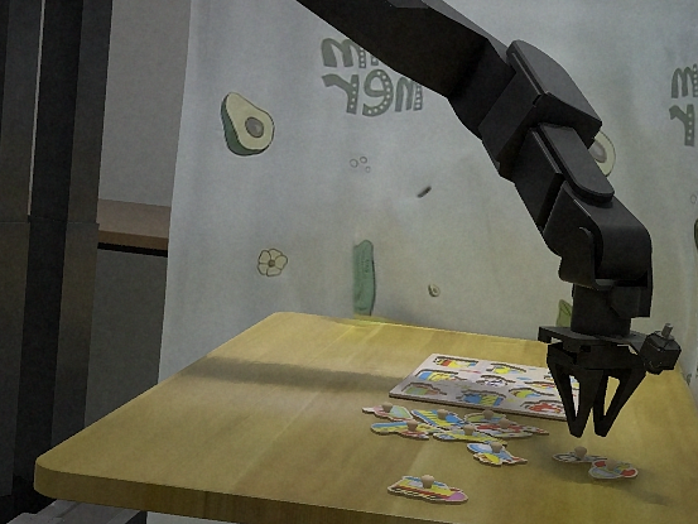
Query: How far off is the point at column 321, row 392 from whoever took this picture in cm?
Result: 151 centimetres
Query: What is the true 3D distance from the point at column 33, row 390 to the point at column 321, row 392 in cm?
Result: 34 centimetres
Query: Please tell me whether the point at column 88, row 481 or the white vehicle puzzle board at column 461, row 392 is farther from the camera.
Result: the white vehicle puzzle board at column 461, row 392
Query: At what distance from the camera does the point at column 509, row 51 appear in cm?
Result: 151 centimetres
Query: From this vantage point, how far off is the point at column 10, row 513 in cm?
Result: 151 centimetres
Query: What depth does the camera see the point at column 372, row 451 at in cm?
Result: 127 centimetres
Query: What's the depth to the point at column 585, row 327 in cm?
Result: 127 centimetres
Query: How far does the point at column 33, row 390 lie from the point of view of this shot in cm?
Result: 156 centimetres
